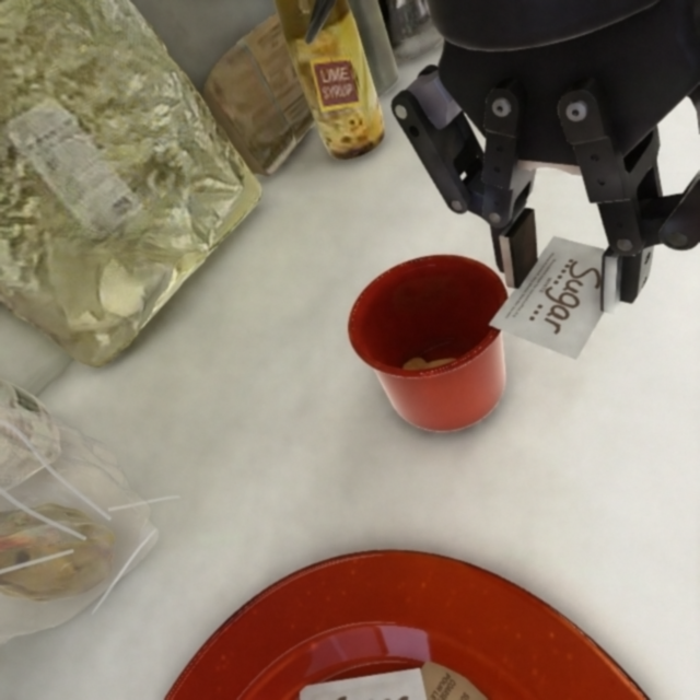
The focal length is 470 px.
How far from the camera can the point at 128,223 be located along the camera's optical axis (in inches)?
17.93

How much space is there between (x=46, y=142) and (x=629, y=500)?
0.499 meters

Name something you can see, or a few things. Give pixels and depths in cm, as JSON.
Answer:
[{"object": "red cup", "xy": [420, 311], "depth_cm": 32.4}, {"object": "white sachet", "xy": [560, 284], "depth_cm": 22.8}]

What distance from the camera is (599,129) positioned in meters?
0.144

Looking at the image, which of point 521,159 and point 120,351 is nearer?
point 521,159

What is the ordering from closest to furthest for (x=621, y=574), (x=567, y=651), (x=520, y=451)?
(x=567, y=651) → (x=621, y=574) → (x=520, y=451)

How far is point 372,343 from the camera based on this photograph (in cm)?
30.3

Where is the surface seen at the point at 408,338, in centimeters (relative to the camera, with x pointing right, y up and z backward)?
(4.2, 0.8, -33.8)

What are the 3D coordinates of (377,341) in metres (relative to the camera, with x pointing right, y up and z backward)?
(0.018, 0.005, -0.311)

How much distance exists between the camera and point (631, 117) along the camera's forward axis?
0.142 metres

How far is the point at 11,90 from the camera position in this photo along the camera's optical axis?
14.70 inches

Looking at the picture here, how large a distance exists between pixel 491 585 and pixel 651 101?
20.5 cm

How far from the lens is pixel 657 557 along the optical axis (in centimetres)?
22.8

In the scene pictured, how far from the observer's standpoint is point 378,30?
598mm

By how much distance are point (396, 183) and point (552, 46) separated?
14.58 inches

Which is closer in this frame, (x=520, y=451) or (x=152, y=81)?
(x=520, y=451)

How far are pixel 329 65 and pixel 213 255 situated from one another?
232 millimetres

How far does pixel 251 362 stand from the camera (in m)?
0.404
